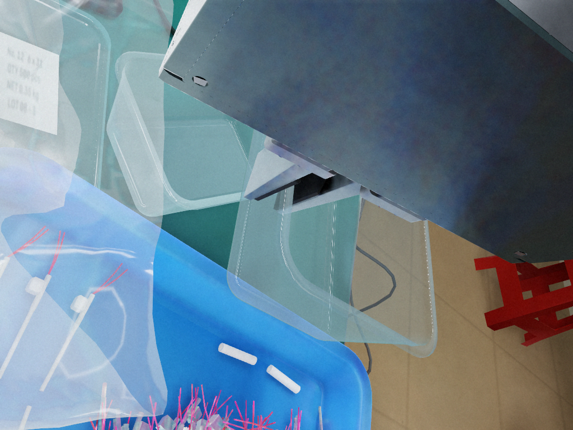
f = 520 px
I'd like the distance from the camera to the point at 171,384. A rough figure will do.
33 centimetres

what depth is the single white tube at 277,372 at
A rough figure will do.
39 centimetres

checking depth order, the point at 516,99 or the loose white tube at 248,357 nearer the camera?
the point at 516,99

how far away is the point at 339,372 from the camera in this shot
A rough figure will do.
41 centimetres

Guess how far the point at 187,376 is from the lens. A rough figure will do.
34 centimetres

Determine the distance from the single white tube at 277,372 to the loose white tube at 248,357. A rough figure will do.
3 centimetres

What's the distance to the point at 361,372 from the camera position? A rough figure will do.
41 centimetres

